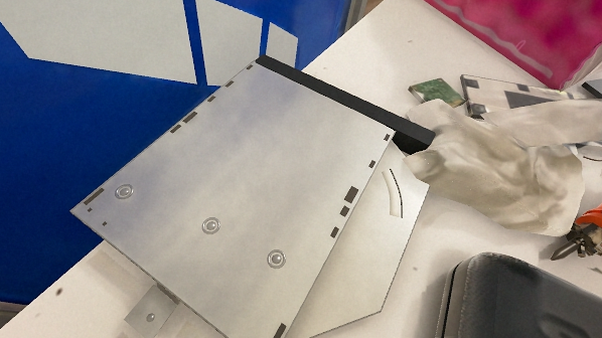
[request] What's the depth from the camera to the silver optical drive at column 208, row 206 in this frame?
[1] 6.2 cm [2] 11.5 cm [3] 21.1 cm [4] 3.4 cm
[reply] [2] 11.5 cm
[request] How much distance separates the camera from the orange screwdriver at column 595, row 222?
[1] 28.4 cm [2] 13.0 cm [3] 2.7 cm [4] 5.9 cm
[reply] [2] 13.0 cm
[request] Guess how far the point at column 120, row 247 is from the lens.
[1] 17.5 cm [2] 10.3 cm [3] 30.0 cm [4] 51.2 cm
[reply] [2] 10.3 cm
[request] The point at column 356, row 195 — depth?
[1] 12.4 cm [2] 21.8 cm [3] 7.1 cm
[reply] [1] 12.4 cm
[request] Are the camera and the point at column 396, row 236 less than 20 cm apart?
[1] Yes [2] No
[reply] [1] Yes
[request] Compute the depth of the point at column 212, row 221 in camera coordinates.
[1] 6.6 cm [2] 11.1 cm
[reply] [2] 11.1 cm
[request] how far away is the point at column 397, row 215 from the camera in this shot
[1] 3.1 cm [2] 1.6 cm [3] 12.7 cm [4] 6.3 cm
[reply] [3] 12.7 cm
